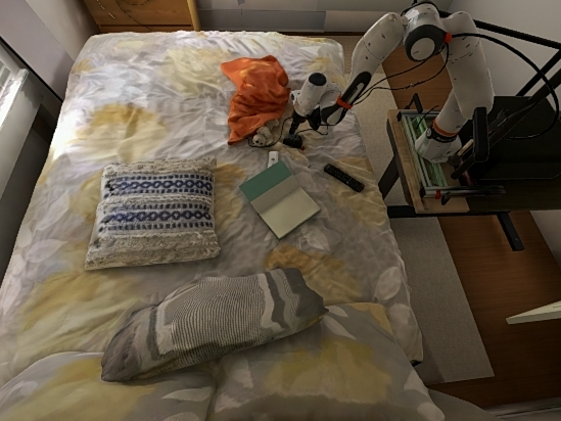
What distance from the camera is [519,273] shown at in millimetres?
1857

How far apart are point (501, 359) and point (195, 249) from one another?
190.8cm

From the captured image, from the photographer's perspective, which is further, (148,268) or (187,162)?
(187,162)

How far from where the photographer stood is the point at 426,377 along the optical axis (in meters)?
1.54

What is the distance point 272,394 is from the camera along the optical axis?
2.346 feet

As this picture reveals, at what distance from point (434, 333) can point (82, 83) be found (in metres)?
2.50

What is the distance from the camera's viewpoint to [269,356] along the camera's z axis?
2.607 feet

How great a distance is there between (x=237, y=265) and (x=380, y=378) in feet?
2.13

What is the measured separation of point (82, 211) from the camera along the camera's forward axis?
1192 millimetres

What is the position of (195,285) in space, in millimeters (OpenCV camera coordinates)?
(-288, 259, 944)

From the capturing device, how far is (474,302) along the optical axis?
1753 millimetres

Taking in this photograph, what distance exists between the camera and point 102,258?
1.05 m

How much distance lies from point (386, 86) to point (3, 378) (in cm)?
314.8

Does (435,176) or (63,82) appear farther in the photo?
(63,82)

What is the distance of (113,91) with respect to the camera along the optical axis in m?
1.54

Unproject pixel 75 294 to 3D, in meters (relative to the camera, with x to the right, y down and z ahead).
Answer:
(-0.761, 0.316, 1.039)

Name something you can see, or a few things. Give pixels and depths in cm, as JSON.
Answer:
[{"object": "orange blanket", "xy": [267, 81], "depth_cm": 146.7}, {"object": "white plush toy", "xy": [265, 140], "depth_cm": 140.2}, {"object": "grey striped pillow", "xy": [224, 309], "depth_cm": 86.1}, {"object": "teal book", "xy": [279, 194], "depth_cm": 125.4}, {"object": "drawer", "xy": [165, 10], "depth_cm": 243.3}]

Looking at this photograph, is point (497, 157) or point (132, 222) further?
point (497, 157)
